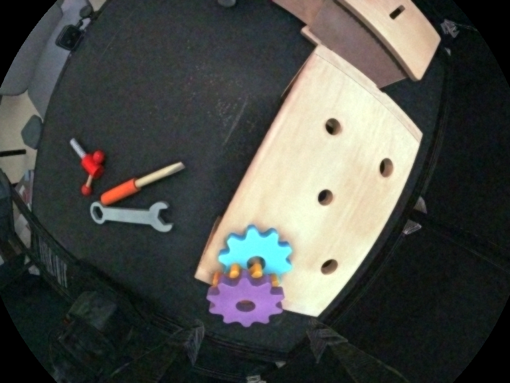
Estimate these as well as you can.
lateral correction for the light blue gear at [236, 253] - 1.3 cm to the left
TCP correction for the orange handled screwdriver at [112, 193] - 20.9 cm to the left and 4.3 cm up
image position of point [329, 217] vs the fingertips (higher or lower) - higher
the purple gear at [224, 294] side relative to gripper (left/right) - left
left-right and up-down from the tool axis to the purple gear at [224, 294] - 2.0 cm to the left and 1.4 cm up
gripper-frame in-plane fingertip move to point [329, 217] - 5.5 cm to the right and 5.3 cm up
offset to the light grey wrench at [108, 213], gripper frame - 23.4 cm to the left, 0.8 cm up and 14.7 cm forward
